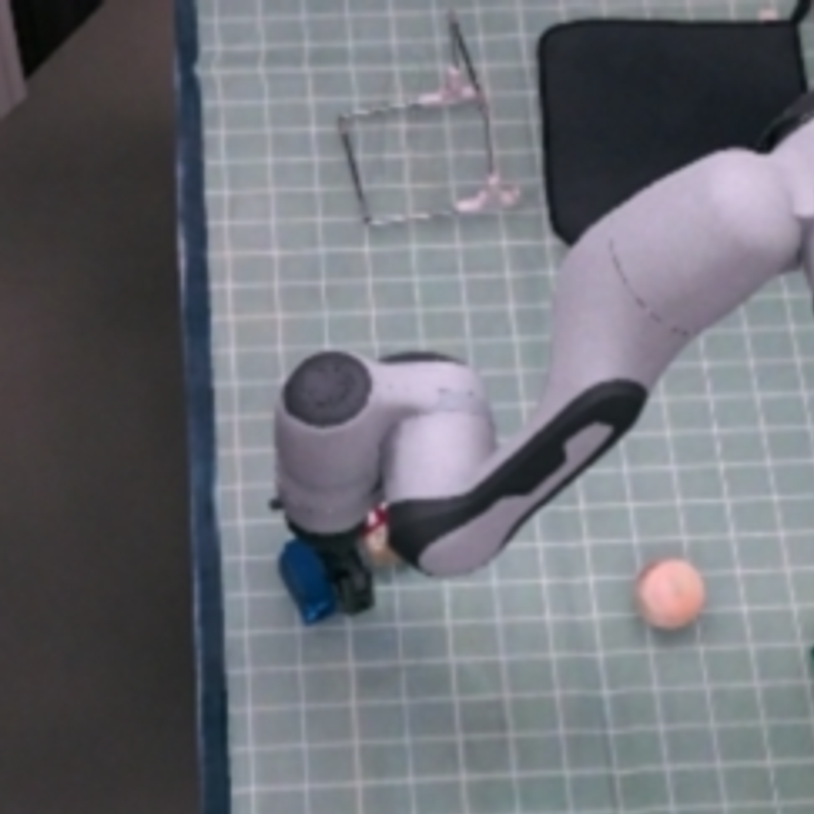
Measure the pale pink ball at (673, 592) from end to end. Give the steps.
Actual size ≈ 6.2 cm
Endpoints: (633, 592), (702, 592)
Size in the image = 702 - 633 = 69 px
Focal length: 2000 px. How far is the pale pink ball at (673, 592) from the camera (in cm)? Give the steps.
Distance from the camera = focal length × actual size / size in the image = 2000 × 6.2 / 69 = 179.7 cm
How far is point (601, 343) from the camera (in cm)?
144.5
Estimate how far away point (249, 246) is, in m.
2.075
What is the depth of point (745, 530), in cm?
193.2
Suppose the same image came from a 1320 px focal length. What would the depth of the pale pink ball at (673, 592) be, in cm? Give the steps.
Distance from the camera = focal length × actual size / size in the image = 1320 × 6.2 / 69 = 118.6 cm
